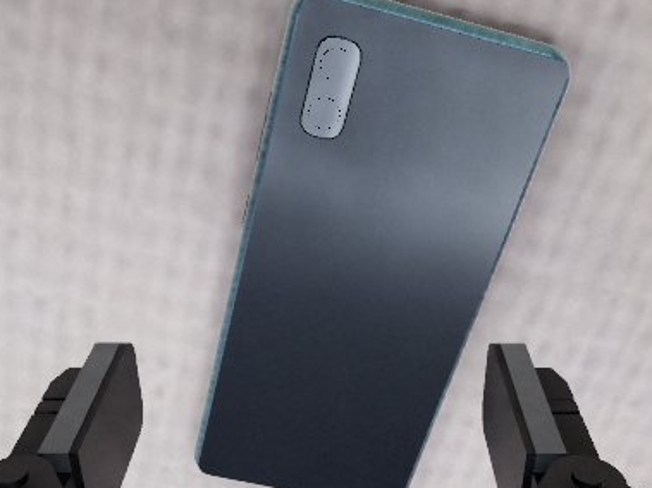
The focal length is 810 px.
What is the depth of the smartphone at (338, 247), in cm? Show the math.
Actual span ≈ 7.4 cm
Opposite edges: (242, 221), (488, 289)
Span in pixels = sqrt((488 - 242)^2 + (289 - 221)^2) = 255 px
Distance = focal length * actual span / span in pixels = 810 * 7.4 / 255 = 23.5 cm
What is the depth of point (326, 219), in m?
0.23
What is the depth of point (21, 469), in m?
0.12
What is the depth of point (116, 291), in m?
0.25
